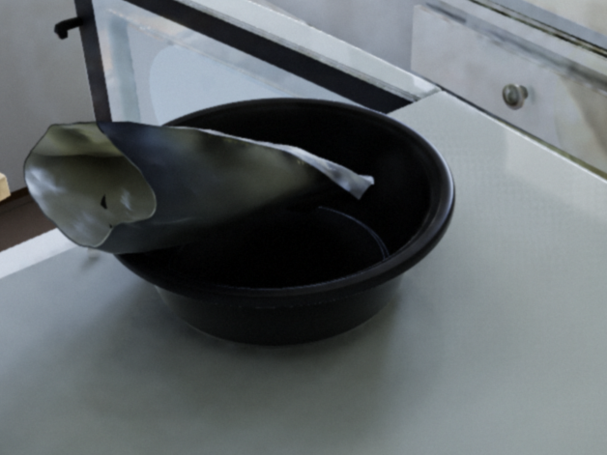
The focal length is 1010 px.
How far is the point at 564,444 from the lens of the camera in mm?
441

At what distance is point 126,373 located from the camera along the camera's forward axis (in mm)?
486

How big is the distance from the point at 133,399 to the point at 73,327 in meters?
0.06

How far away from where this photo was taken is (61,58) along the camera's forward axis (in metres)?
2.29

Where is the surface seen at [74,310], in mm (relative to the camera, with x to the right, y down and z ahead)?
(-118, 43, 523)

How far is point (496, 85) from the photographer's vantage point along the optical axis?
1356 mm

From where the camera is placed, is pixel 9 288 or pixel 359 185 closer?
pixel 359 185

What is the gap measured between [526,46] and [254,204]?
930 mm

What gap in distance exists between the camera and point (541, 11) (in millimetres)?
1253

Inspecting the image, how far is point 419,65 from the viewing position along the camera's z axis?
147.0 centimetres

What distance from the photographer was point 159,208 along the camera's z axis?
42.3 centimetres

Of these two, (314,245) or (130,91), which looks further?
(130,91)

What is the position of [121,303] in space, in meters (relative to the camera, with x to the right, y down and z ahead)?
(-0.095, 0.040, 0.527)

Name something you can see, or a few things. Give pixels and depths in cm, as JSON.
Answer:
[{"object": "crumpled chip bag", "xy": [178, 170], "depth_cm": 43.6}]

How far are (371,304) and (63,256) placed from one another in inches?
7.16

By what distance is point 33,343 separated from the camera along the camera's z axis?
1.655 feet

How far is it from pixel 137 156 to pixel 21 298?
0.461ft

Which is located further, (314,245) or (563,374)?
(314,245)
